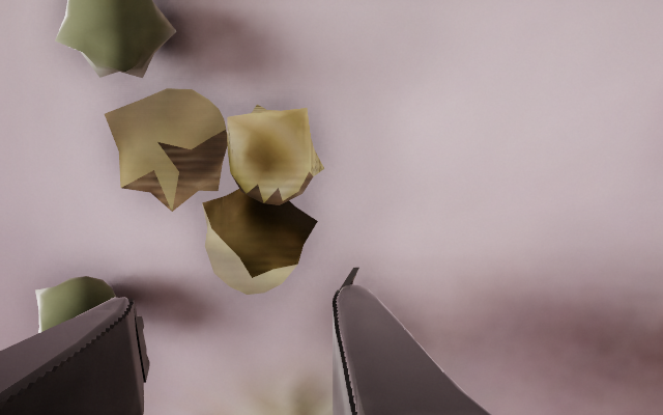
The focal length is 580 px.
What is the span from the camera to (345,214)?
3.52 inches

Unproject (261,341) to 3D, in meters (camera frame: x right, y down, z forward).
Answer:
(-0.012, 0.023, 0.100)

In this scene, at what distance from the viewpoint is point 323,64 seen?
79mm

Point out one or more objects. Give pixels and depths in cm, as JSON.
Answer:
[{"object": "green seed pod", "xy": [122, 27], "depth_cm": 6.6}]

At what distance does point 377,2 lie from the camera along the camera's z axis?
76mm

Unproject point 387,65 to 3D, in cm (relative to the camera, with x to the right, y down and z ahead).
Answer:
(0.8, -2.0, 8.0)

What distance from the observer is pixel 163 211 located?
3.51 inches

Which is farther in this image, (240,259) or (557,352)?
(557,352)

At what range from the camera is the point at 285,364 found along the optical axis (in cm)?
10.3

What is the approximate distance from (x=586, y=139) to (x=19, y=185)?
8.5 centimetres

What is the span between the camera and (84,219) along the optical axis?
0.090 m

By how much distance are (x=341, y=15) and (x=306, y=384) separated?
0.211 ft

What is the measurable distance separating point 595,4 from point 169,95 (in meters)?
0.057

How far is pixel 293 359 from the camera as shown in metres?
0.102

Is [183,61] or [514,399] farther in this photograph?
[514,399]

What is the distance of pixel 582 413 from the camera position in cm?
10.8

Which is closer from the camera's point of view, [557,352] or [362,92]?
[362,92]

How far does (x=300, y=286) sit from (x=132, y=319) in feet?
0.101
